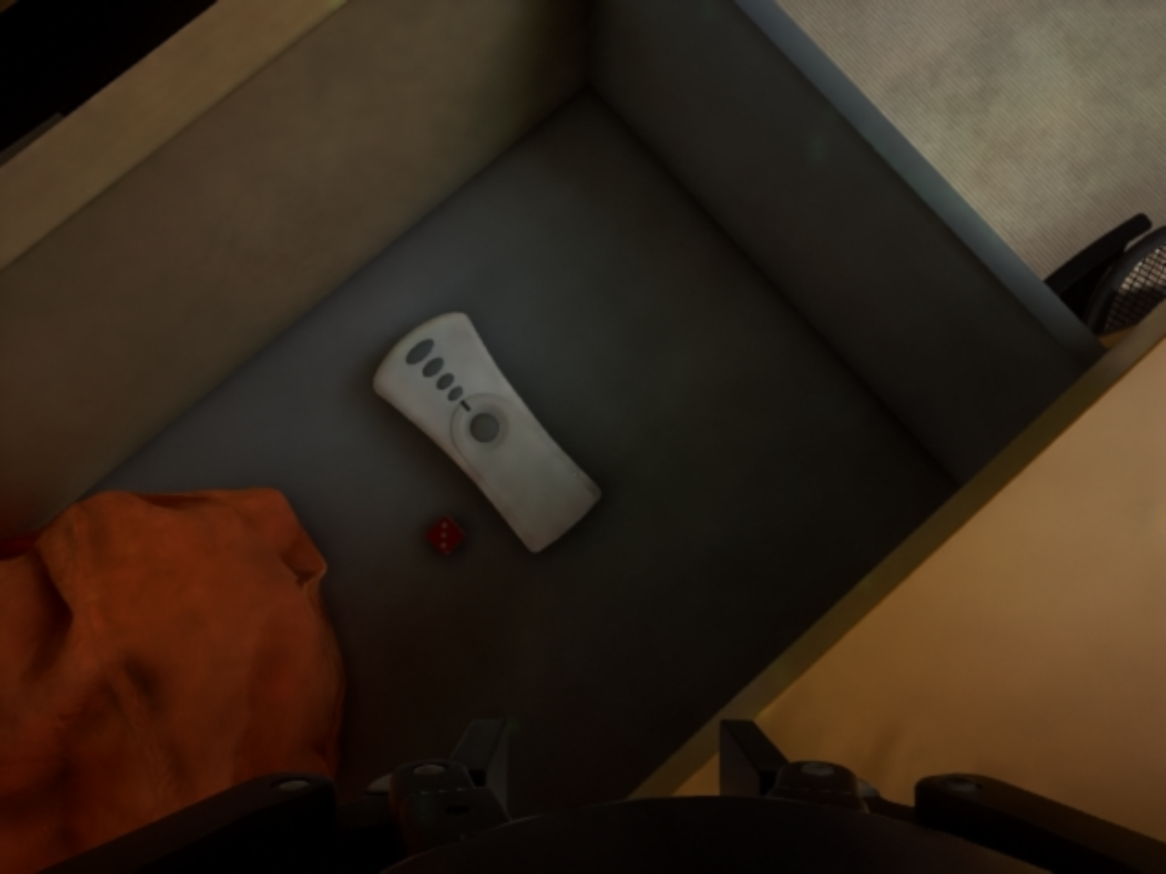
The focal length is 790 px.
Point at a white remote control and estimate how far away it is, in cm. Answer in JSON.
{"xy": [450, 388], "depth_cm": 40.3}
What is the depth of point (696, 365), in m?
0.441
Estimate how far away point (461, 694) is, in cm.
41.9
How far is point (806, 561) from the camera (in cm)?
42.9
